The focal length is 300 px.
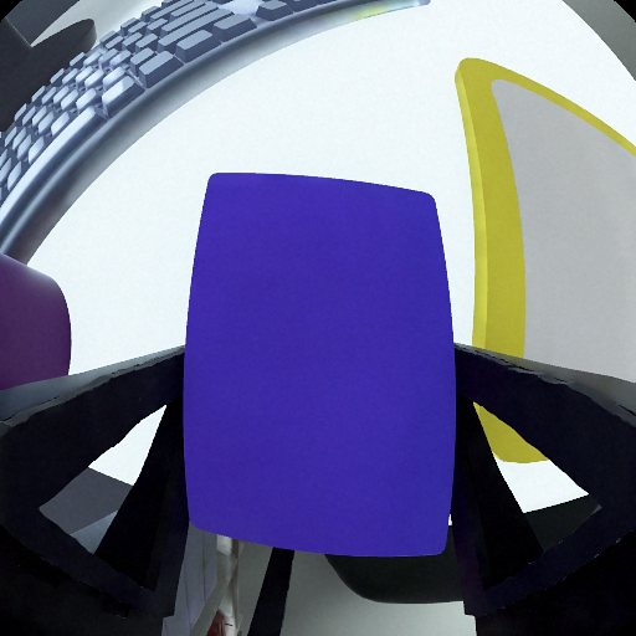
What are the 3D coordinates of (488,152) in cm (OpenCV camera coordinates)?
(7.1, -6.9, 9.7)

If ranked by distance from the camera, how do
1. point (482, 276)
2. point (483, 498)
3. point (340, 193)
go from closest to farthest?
1. point (483, 498)
2. point (340, 193)
3. point (482, 276)

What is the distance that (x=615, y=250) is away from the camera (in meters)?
0.090

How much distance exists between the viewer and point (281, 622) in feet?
1.122

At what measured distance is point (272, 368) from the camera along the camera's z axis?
60mm

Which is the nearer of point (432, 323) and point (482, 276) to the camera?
point (432, 323)

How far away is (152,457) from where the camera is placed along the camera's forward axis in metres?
0.055

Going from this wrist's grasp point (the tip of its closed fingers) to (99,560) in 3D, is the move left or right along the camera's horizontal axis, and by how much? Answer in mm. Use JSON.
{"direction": "left", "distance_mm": 32}

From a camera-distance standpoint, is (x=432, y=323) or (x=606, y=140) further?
(x=606, y=140)

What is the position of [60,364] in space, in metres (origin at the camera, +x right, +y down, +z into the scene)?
(-0.103, 0.019, 0.088)

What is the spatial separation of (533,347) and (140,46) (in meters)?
0.246

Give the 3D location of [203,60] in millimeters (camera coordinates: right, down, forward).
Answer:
(-58, -129, 103)

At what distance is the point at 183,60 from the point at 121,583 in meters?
0.196

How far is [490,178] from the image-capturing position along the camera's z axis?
9.5 centimetres

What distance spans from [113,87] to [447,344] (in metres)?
0.184

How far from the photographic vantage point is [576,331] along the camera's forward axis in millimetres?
84

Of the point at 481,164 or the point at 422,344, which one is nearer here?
the point at 422,344

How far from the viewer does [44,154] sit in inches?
3.51

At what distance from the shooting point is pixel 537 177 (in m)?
0.095

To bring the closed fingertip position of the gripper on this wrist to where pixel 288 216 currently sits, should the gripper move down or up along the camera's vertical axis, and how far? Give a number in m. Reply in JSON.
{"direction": "up", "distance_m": 0.036}

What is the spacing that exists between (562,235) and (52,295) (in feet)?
0.694

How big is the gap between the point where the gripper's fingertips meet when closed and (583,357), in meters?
0.102

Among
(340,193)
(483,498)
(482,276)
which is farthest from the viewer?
(482,276)

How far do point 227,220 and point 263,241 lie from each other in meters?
0.011

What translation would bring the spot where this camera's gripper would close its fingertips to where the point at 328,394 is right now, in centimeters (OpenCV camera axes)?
(0.2, 0.4, -1.7)

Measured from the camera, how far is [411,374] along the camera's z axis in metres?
0.060

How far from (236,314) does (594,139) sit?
21.7 centimetres
